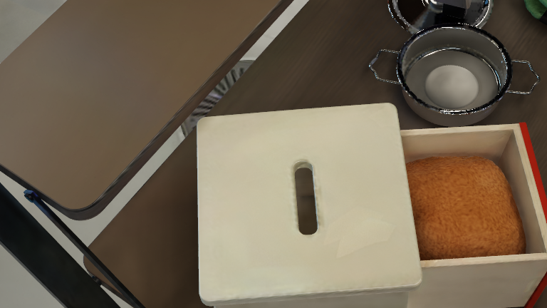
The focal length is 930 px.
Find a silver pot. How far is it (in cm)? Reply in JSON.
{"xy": [464, 82], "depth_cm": 82.9}
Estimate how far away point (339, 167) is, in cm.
66.6
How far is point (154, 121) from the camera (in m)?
0.676
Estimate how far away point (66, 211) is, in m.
0.646
